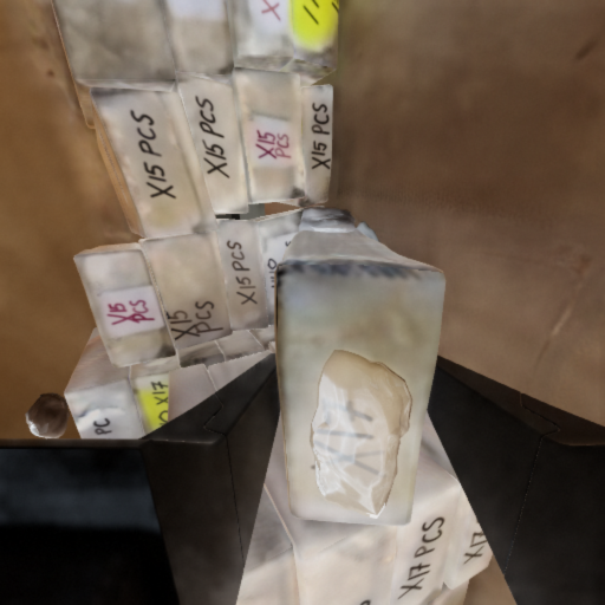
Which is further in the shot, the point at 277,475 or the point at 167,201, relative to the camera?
the point at 167,201

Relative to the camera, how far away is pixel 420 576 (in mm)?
157

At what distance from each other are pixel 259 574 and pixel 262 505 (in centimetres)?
2.4

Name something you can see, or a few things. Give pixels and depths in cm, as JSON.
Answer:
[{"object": "packet", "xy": [162, 203], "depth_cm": 22.0}]

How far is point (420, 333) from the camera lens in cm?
8.2

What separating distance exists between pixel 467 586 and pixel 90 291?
1.072ft

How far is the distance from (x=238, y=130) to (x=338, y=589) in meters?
0.279

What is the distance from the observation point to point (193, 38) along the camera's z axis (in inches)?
8.01

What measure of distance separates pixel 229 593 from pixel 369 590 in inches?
4.42

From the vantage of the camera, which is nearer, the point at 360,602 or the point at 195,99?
the point at 360,602

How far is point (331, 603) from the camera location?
0.416ft

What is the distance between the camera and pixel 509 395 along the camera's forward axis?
70mm

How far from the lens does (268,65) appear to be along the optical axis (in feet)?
0.758

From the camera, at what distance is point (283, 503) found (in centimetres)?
13.4

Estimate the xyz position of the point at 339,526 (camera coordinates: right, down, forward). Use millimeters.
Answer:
(15, 91, 123)

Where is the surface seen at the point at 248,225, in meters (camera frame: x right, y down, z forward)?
(-0.046, -0.066, 0.258)

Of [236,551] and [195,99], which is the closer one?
[236,551]

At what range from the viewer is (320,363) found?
0.087 metres
